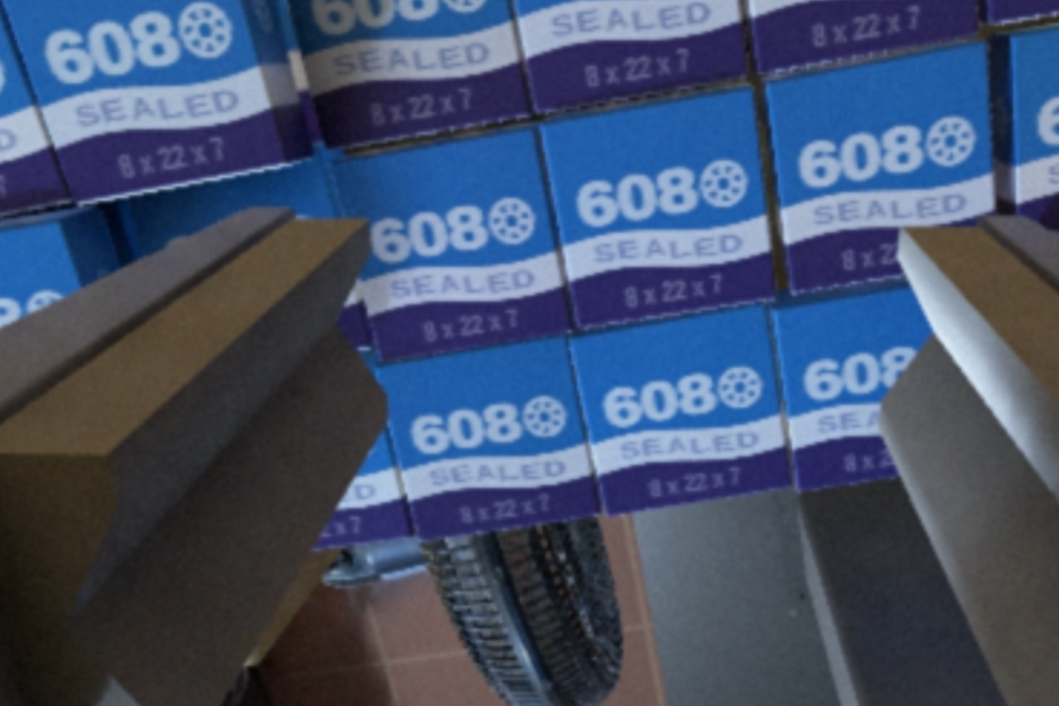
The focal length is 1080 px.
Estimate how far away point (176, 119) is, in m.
0.166
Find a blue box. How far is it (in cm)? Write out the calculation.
Pixel: (127, 99)
Edge pixels: (34, 92), (280, 25)
Size in the image = √((280 − 34)² + (92 − 25)²) = 255 px
Actual size ≈ 3.8 cm
Distance = focal length × actual size ÷ size in the image = 1080 × 3.8 ÷ 255 = 16.1 cm
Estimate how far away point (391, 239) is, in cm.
18.6
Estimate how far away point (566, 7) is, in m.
0.172
